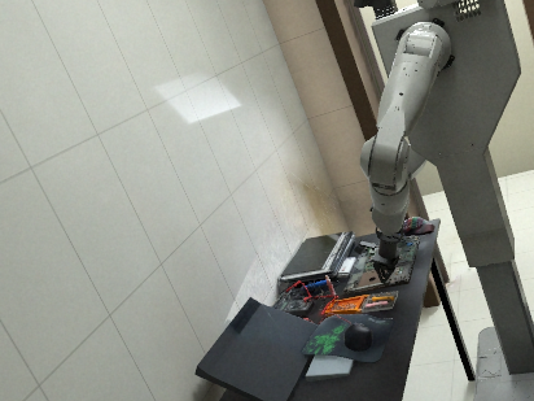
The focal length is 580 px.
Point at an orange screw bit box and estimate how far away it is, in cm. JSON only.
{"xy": [349, 305], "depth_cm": 197.8}
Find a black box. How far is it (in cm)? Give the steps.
Location: (274, 369)
Edge pixels: (221, 334), (301, 369)
Apparent size = sqrt((301 - 221)**2 + (369 - 334)**2) = 87 px
True size ~ 26.1 cm
Distance = focal length * true size / apparent size = 580 * 26.1 / 87 = 174.0 cm
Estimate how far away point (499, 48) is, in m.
1.693
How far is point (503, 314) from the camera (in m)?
2.055
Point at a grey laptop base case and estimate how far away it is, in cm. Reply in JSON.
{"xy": [353, 287], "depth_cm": 208.7}
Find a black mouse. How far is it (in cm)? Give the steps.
Location: (353, 335)
Edge pixels: (343, 337), (371, 337)
Apparent size = 371 - 343 = 28 px
True size ~ 8.6 cm
Distance = focal length * true size / apparent size = 580 * 8.6 / 28 = 178.1 cm
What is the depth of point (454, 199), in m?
1.907
